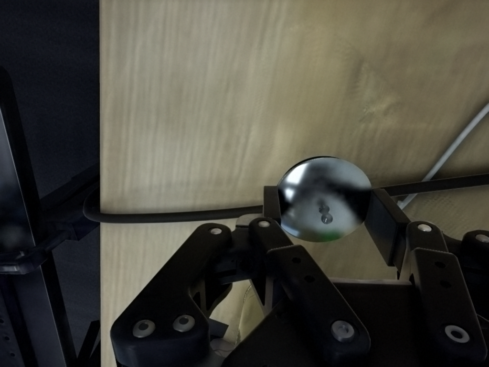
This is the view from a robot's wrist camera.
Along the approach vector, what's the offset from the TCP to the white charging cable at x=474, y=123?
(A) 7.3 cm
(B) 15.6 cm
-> A
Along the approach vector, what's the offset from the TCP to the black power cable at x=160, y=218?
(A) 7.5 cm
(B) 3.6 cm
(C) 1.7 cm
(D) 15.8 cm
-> A
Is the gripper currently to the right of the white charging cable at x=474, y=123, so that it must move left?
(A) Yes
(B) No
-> B
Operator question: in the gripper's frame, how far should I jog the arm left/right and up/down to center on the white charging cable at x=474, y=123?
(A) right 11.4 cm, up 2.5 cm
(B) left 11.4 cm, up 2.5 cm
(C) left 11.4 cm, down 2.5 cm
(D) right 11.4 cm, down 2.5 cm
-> A
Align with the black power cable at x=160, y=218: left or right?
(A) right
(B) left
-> B
